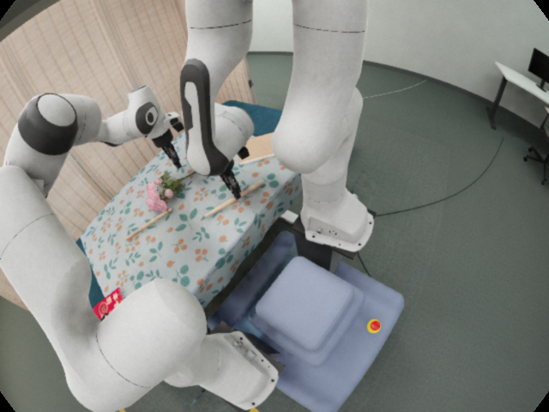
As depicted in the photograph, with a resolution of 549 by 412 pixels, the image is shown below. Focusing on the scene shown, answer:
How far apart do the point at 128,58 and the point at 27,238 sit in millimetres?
1151

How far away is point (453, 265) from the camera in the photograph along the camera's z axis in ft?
3.75

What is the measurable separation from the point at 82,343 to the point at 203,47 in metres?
0.43

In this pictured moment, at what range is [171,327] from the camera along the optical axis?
20.0cm

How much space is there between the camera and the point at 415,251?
126.6 centimetres

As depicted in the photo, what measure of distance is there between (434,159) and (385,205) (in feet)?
2.59

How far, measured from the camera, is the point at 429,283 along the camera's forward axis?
3.695 ft

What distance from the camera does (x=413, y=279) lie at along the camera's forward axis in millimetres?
1169

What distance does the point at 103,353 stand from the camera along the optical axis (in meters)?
0.17

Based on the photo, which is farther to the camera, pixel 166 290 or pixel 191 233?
pixel 191 233

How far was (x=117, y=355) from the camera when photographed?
0.554 ft

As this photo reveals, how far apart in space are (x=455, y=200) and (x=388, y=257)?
2.678ft

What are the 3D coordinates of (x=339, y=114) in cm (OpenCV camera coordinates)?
(10.0, -14.1, 32.4)

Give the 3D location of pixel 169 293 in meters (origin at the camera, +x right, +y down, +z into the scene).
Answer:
(-0.117, 0.097, 0.223)

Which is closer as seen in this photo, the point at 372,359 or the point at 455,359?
the point at 372,359

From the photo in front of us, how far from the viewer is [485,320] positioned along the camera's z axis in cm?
86.6

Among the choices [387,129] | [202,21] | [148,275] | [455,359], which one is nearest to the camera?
[202,21]
